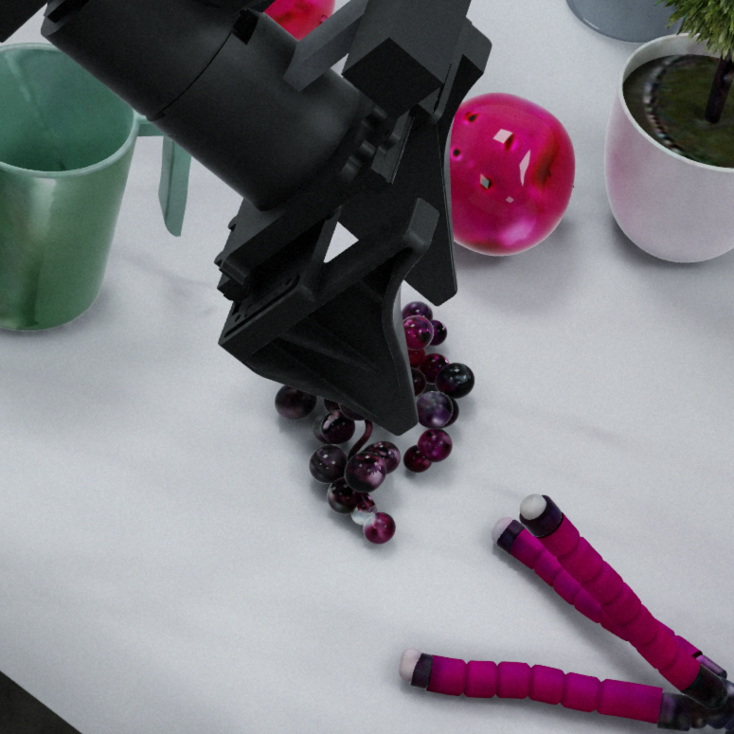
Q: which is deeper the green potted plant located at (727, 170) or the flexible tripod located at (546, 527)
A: Probably the green potted plant.
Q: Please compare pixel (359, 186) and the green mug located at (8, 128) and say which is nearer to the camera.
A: The closer one is pixel (359, 186).
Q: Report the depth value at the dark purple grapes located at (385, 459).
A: Roughly 1.24 meters from the viewpoint.
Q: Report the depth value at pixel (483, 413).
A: I'd say 1.30 meters.
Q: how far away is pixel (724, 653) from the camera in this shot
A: It's about 1.23 meters away.
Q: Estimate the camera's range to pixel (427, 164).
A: It's 1.06 meters away.
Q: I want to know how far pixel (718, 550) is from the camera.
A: 1.27 meters or so.
